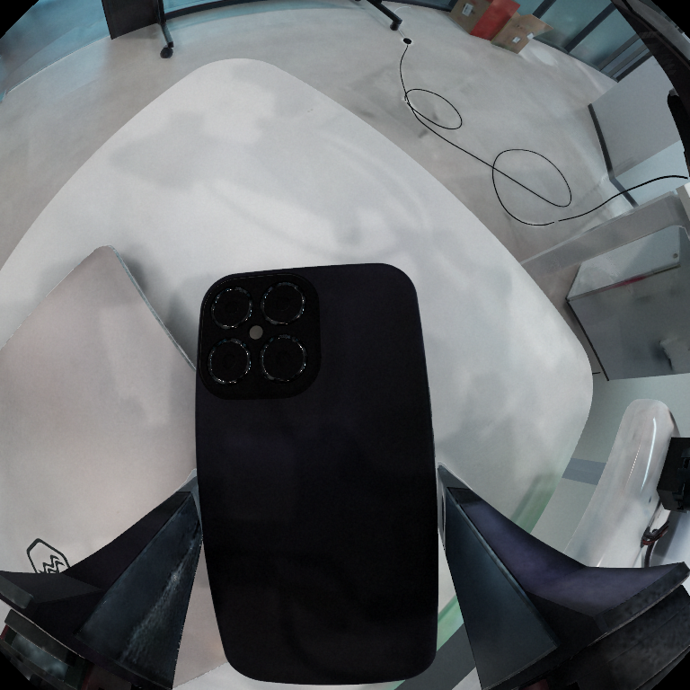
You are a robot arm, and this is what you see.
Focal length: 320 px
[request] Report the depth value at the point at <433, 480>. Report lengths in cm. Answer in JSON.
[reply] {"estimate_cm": 9.3}
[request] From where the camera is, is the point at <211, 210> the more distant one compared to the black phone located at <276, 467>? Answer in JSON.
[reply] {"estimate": true}
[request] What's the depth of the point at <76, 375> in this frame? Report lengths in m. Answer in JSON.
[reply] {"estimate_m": 0.119}
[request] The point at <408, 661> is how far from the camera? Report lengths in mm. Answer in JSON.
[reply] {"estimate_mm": 73}
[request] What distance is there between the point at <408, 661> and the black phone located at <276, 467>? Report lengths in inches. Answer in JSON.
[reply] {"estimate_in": 3.6}
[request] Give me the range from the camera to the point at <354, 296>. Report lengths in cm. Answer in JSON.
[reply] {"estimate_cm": 10.9}
